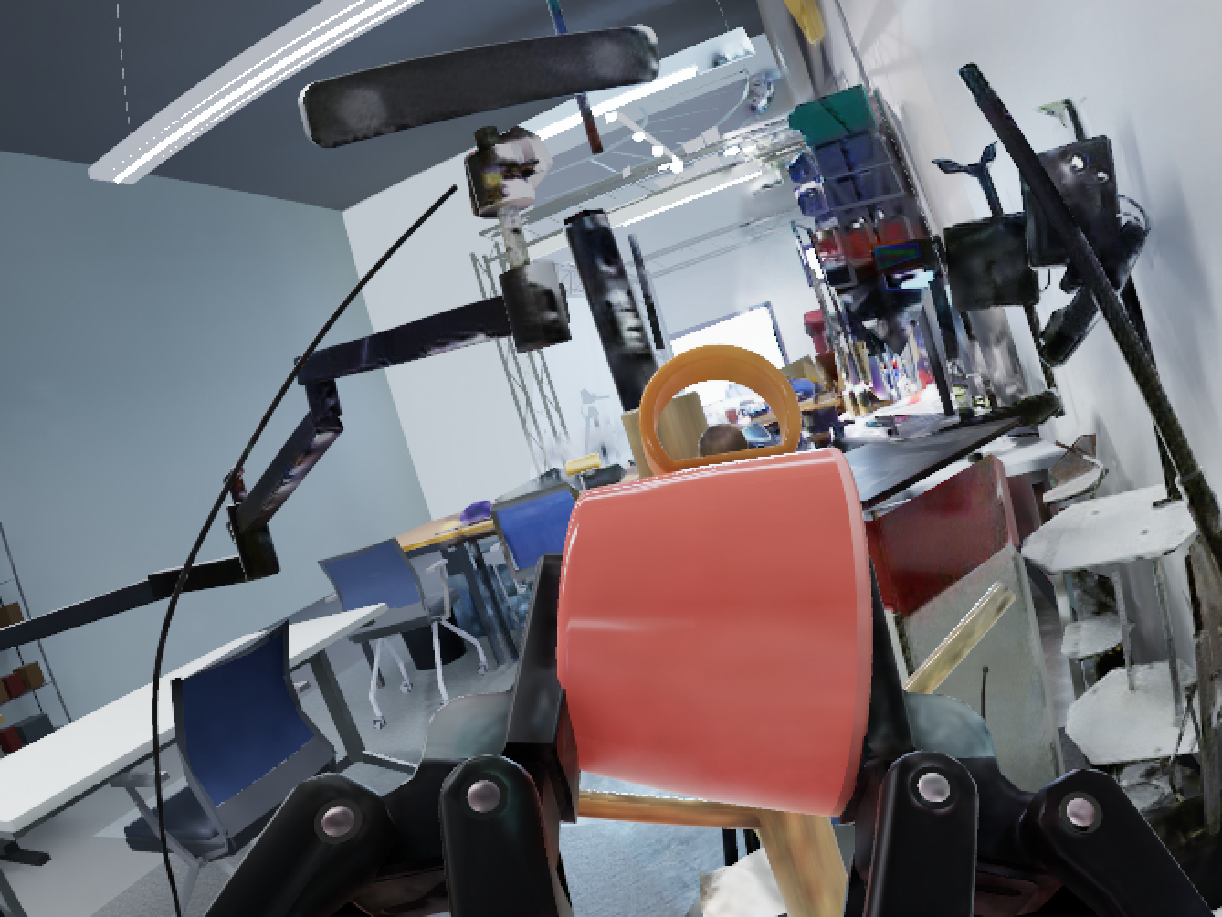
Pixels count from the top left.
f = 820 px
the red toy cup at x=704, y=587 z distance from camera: 0.102m
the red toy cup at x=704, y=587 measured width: 0.041m
